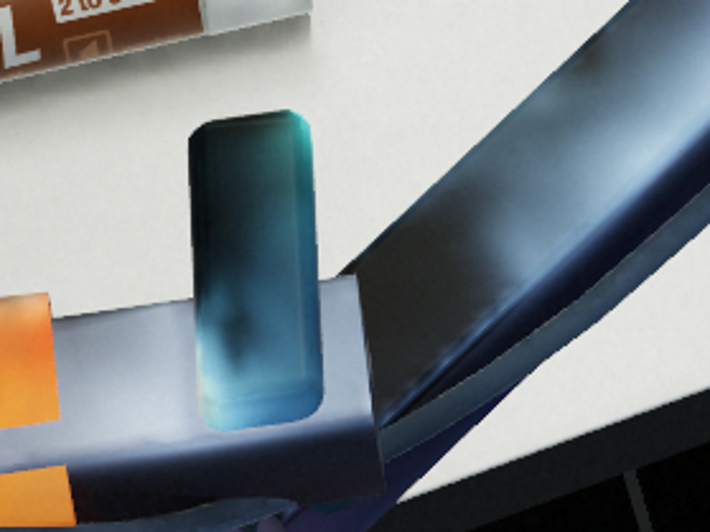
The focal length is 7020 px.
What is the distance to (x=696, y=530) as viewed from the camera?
6.009ft

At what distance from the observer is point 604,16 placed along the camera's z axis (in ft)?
3.816

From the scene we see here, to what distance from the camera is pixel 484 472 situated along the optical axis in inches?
44.51

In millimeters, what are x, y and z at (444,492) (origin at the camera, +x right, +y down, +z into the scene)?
(14, 37, 1132)

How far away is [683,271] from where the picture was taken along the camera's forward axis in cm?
114.3

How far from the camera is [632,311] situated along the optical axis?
1.140 m

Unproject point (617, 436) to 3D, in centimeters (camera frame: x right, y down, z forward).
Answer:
(4.3, 2.8, 113.9)

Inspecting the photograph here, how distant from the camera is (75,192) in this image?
3.783 feet

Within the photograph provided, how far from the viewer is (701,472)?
1839 mm

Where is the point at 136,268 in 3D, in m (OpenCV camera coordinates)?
(-0.036, 0.000, 1.147)

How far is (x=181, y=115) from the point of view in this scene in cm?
115.8

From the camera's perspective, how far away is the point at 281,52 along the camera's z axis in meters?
1.162
